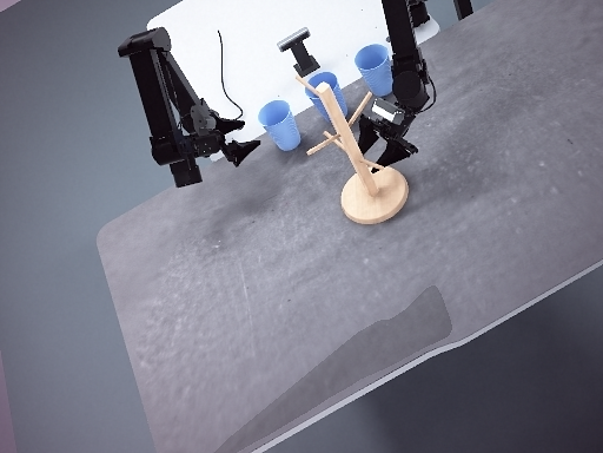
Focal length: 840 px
In camera coordinates, the wooden mug tree at pixel (386,189) has a depth of 6 ft.
From the lens, point (575,269) is about 5 ft away.
Of point (542,127) and point (577,450), the more distant from the viewpoint is point (577,450).
Between point (73,355) and point (430,152), the one closer to the camera is point (430,152).
The actual distance between point (542,127) and point (73,355) is close to 6 ft.
In camera coordinates, point (114,323) has a depth of 10 ft.
The photo places point (432,236) at a depth of 6 ft.
